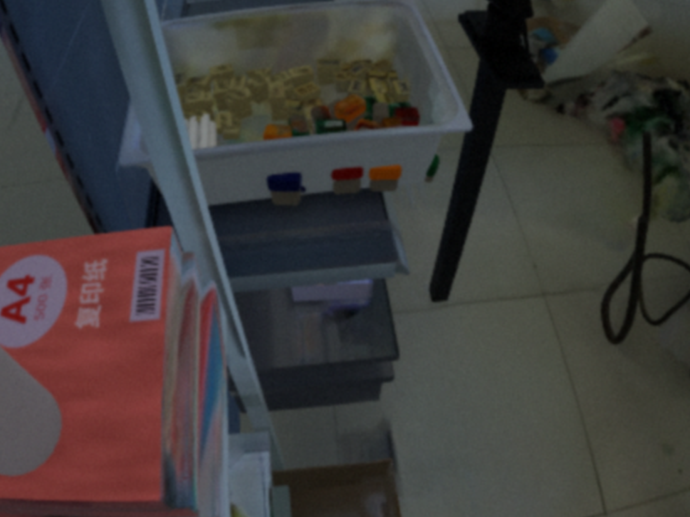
Q1. is the white tub at (395,41) further away than 0.33 m from cam
Options: No | Yes
A1. Yes

Q2. is the spot at (126,271) further away than 0.74 m from cam
Options: No | Yes
A2. No

Q3. is the spot at (358,15) further away than 0.3 m from cam
Options: No | Yes
A3. Yes

Q4. is the spot at (111,480) further away than 0.52 m from cam
Options: No | Yes
A4. No

Q5. is the spot at (32,316) further away than 0.23 m from cam
Options: Yes | No
A5. Yes

Q6. is the spot at (74,417) further away than 0.2 m from cam
Options: No | Yes
A6. Yes

Q7. Quick sanity check: the spot at (435,158) more than 0.5 m out from the camera?
Options: Yes | No
A7. Yes

